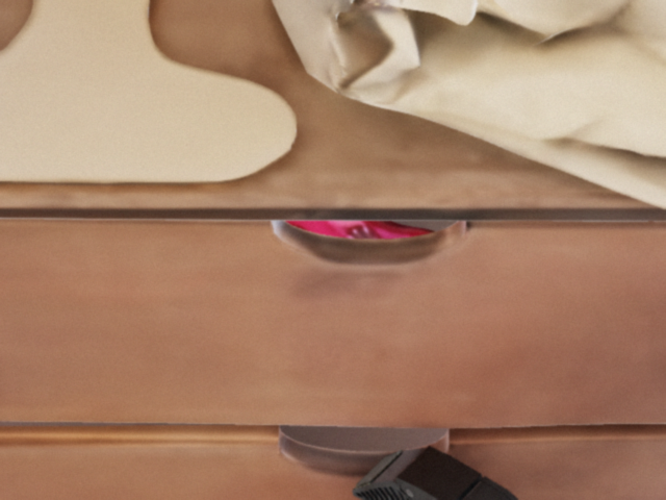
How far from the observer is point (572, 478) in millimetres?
1147

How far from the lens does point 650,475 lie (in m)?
1.143

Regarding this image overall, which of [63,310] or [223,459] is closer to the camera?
[63,310]

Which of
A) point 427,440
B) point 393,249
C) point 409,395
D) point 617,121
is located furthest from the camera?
point 427,440

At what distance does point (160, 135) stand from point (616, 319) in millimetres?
228

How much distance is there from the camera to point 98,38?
1.048 meters

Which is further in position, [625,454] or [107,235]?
[625,454]

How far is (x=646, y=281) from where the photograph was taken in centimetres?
102.8

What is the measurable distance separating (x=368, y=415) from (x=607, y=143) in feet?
0.715

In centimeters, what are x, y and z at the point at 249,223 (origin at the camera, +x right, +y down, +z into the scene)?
(-3.7, -1.2, 101.0)

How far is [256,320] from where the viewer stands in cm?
106.4

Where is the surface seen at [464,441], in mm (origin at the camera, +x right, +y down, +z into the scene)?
(66, 95, 1126)

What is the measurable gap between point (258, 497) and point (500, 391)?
0.500 ft

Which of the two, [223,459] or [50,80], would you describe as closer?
[50,80]

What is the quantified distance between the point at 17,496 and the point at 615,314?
33.6 centimetres

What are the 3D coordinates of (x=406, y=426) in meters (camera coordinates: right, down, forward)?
(0.036, 0.087, 1.122)

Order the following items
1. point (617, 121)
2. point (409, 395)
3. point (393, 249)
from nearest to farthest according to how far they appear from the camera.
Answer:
1. point (617, 121)
2. point (393, 249)
3. point (409, 395)

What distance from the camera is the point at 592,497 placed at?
3.806 ft

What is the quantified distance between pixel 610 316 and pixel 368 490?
16.1 cm

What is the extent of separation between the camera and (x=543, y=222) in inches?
39.45

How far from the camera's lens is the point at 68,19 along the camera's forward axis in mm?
1057

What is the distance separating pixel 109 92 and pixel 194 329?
4.86 inches

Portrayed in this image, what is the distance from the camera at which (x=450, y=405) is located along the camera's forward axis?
1.107 m
